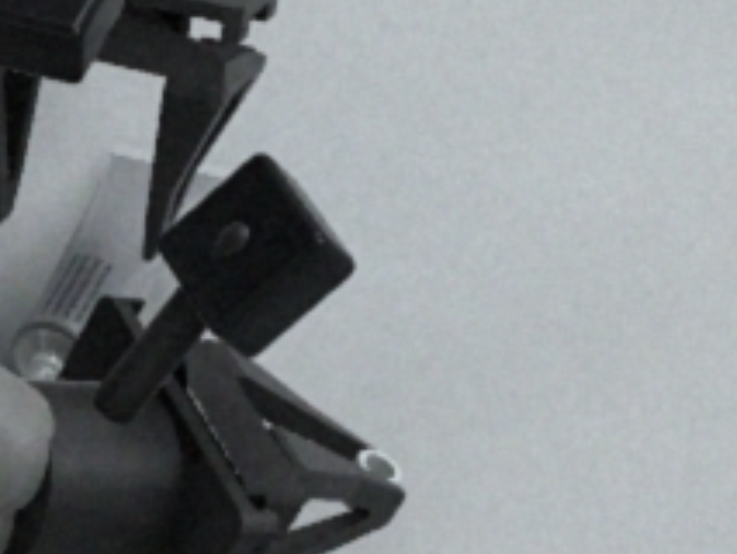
Of the point at [724, 271] and the point at [164, 181], the one farther from the camera is the point at [724, 271].
Of the point at [230, 514] and the point at [60, 122], the one farther from the camera is the point at [60, 122].
The estimated depth of the point at [648, 420] from the camera is 82.4 cm.
The distance between the camera and the point at [461, 344] comes out to 84.3 cm.
Seen from the camera, the point at [181, 25] lies at a depth of 77.7 cm.
The direct distance between the point at [60, 122] and the point at [181, 25] works out to 15.2 cm.
